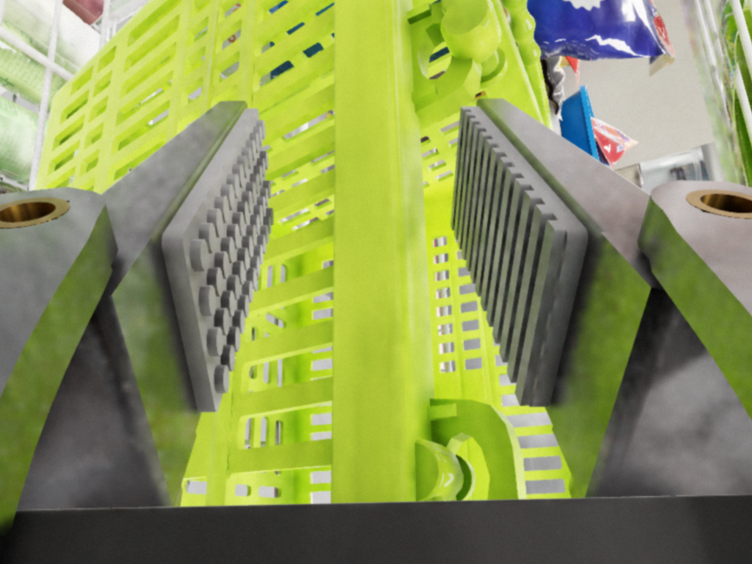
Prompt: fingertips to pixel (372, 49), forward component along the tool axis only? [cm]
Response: 2.2 cm

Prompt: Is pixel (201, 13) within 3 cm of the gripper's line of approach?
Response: no

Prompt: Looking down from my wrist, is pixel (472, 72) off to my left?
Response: no

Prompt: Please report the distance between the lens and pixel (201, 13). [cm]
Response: 18.2 cm

